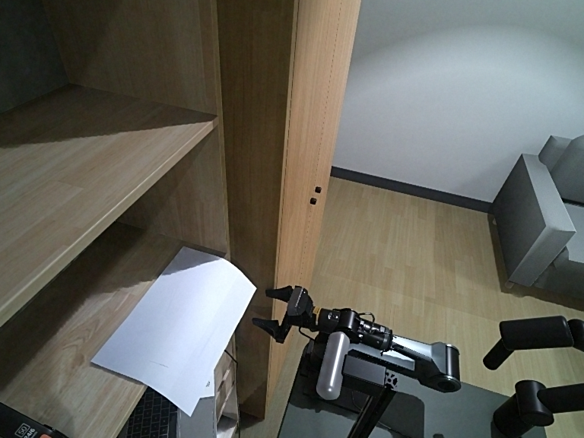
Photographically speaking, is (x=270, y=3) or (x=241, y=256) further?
(x=241, y=256)

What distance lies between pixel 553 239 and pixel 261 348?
170.0 cm

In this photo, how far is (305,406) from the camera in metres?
0.919

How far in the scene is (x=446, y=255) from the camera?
8.132 feet

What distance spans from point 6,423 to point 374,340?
676 millimetres

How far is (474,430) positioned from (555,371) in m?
1.375

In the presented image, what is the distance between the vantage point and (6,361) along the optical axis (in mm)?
601

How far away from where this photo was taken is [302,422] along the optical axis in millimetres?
890

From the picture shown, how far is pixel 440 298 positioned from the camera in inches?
86.14

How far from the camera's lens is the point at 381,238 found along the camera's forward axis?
2556 mm

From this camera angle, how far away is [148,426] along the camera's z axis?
0.834 meters

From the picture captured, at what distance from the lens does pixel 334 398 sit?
1.273 ft

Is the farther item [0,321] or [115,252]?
[115,252]

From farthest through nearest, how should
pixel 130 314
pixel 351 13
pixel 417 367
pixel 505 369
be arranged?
pixel 505 369 > pixel 351 13 > pixel 417 367 > pixel 130 314

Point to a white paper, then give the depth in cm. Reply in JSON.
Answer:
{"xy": [179, 327], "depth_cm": 66.9}

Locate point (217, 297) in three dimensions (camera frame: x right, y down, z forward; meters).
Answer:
(-0.157, 0.165, 0.743)

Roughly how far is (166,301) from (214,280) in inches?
4.17

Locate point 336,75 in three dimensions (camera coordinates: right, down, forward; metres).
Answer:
(0.134, -0.431, 1.065)
